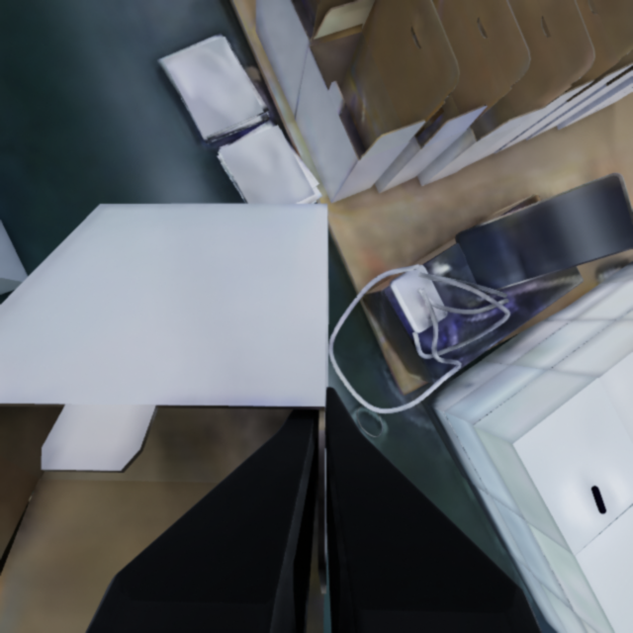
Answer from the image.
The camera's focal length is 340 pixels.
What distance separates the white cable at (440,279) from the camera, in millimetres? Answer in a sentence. The white cable at (440,279) has a depth from the camera of 318 millimetres.
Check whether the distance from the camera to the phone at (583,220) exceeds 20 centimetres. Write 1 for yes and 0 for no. 1
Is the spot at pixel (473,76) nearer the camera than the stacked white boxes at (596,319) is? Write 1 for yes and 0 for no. 1
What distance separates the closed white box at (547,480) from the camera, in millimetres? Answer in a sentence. From the lens, the closed white box at (547,480) is about 276 millimetres away.
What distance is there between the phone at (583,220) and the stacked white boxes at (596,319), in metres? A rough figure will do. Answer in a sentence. The segment joining the phone at (583,220) and the stacked white boxes at (596,319) has a length of 0.13 metres.
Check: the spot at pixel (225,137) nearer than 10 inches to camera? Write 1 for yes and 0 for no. 0
